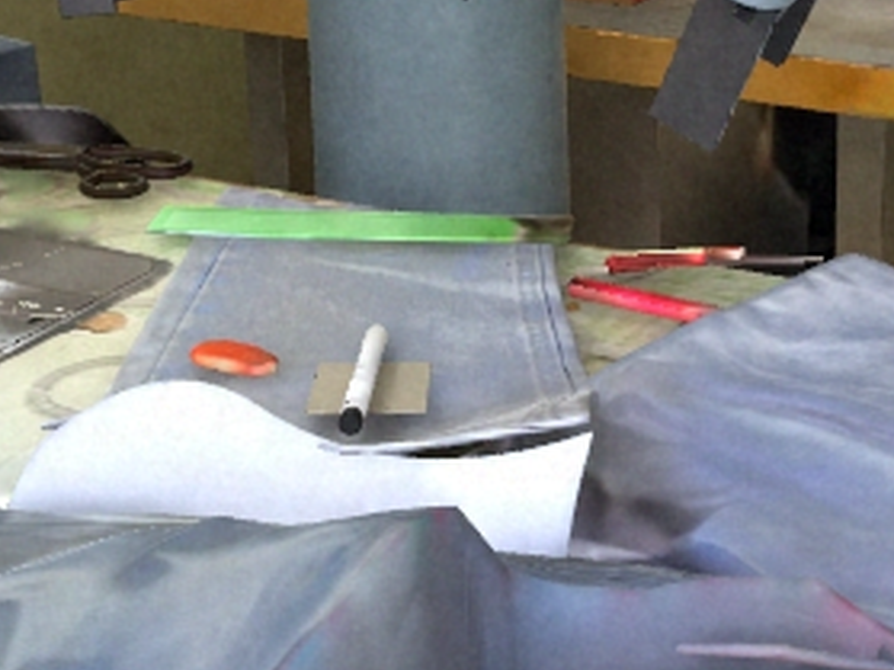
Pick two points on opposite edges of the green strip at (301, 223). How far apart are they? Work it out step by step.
Actual size ≈ 21.2 cm
Edges: (154, 220), (569, 231)
Apparent size = sqrt((569 - 154)^2 + (231 - 220)^2) = 415 px
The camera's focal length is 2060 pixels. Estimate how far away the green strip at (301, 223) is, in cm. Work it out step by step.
Distance = focal length * actual size / apparent size = 2060 * 21.2 / 415 = 105.2 cm
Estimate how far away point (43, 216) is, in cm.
107.9
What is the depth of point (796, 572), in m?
0.721
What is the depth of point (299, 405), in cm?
85.6
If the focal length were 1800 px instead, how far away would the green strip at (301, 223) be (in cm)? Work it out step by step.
Distance = focal length * actual size / apparent size = 1800 * 21.2 / 415 = 92.0 cm
